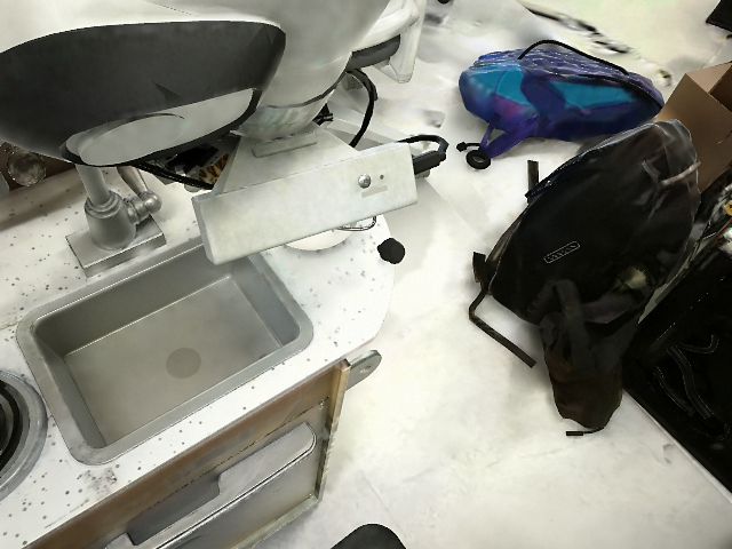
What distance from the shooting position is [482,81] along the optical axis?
147.7 centimetres

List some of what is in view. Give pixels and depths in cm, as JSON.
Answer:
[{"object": "dark bag", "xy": [572, 341], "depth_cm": 115.6}, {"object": "backpack", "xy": [649, 195], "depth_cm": 109.2}, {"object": "tap lever", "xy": [149, 200], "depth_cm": 63.4}, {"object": "hanging utensil", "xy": [22, 170], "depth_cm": 61.6}, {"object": "blue bag", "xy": [530, 98], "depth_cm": 153.4}, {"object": "faucet", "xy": [94, 188], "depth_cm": 57.4}]

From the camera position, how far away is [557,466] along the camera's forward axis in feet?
3.82

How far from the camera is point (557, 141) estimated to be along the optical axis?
5.655ft

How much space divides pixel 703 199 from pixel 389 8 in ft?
2.56

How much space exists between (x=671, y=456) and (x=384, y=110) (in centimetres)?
113.8

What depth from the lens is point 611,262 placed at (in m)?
1.08

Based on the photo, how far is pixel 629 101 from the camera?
1.70 m

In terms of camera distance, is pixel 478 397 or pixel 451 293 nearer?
pixel 478 397

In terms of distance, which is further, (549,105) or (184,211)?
(549,105)

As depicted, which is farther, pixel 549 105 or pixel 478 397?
pixel 549 105

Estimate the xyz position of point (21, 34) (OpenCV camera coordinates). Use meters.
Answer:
(-0.098, -0.068, 0.168)

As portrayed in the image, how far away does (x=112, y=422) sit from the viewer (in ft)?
2.01

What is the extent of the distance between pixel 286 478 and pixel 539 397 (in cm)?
62.0

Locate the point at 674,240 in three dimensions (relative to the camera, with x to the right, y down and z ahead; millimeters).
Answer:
(592, -65, 1137)

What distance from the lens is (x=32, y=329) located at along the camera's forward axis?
1.933ft

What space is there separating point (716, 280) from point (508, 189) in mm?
685

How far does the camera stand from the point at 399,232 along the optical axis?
1457 millimetres
